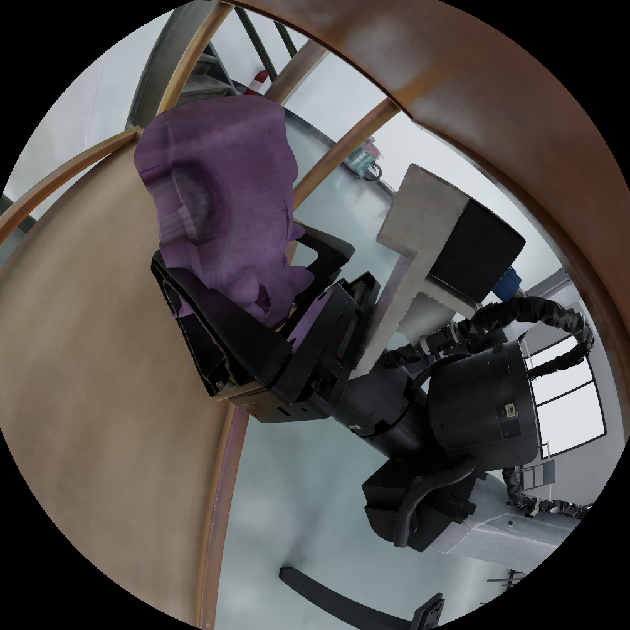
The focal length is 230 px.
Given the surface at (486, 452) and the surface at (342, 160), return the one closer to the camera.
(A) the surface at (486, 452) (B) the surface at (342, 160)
A
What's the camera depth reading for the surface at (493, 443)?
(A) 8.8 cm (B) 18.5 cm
A
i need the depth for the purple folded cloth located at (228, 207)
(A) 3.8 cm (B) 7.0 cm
B
